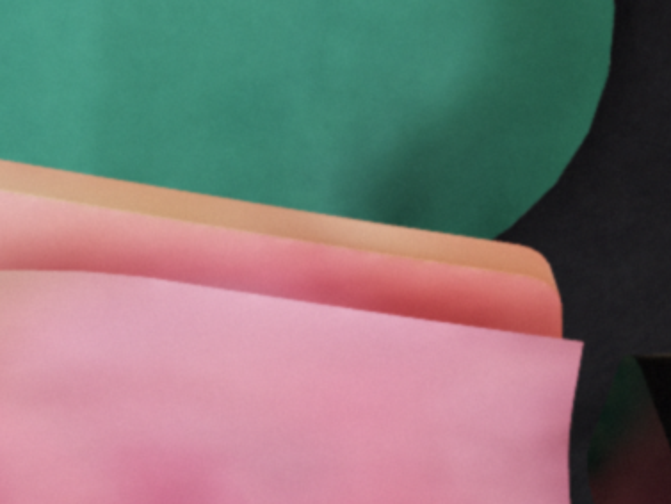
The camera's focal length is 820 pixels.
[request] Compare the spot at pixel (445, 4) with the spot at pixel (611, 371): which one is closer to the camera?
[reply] spot at pixel (445, 4)
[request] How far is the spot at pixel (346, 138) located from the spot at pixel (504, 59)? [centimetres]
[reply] 2.9
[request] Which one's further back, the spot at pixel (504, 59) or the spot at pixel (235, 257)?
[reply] spot at pixel (504, 59)
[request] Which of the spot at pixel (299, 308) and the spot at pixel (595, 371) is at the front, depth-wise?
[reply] spot at pixel (299, 308)
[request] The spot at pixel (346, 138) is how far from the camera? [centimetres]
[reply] 14.1
